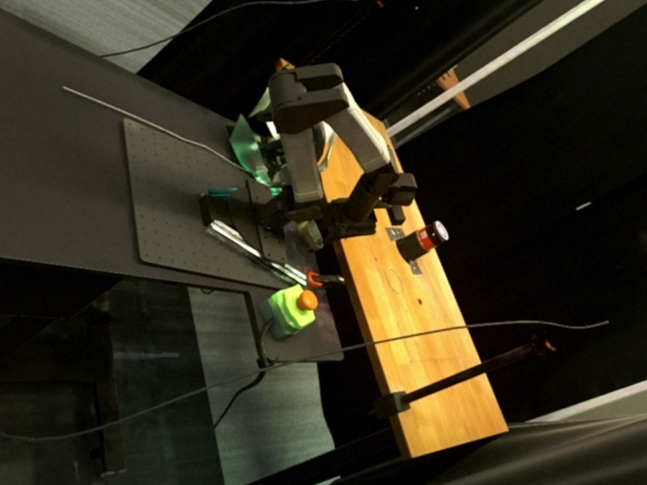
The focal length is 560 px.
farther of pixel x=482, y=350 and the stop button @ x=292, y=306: pixel x=482, y=350
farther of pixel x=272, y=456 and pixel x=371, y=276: pixel x=272, y=456
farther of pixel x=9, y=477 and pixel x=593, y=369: pixel x=593, y=369
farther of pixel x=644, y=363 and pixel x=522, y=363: pixel x=522, y=363
